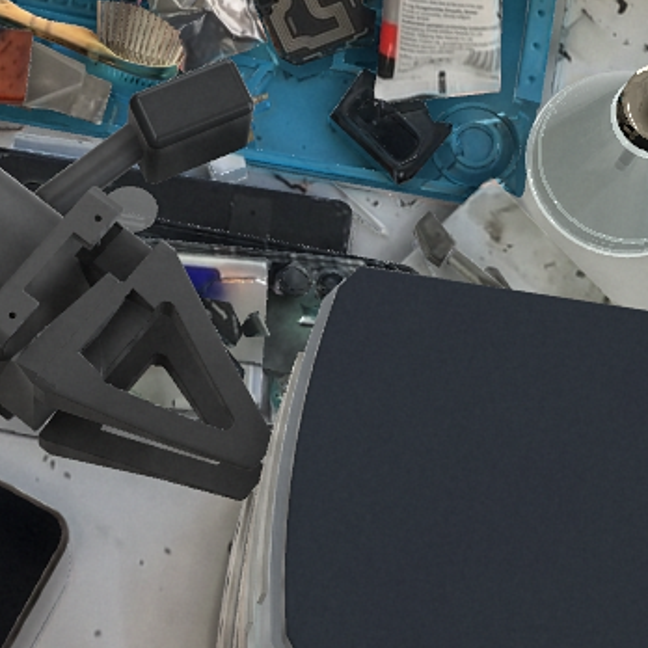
Taking depth into account, the clear dispensing bottle at 602,200 and the point at 552,516 are 296 mm apart.
The segment joining the point at 449,67 and the point at 464,127 has a length of 26 mm.
From the viewpoint of this photo, the clear dispensing bottle at 602,200 is 1103 mm away.
In camera coordinates, the point at 552,516 has a depth of 831 mm.
The camera sees the point at 270,239 at a depth of 1115 mm.
The distance from the camera to the point at 449,67 comes out to 1138 mm.
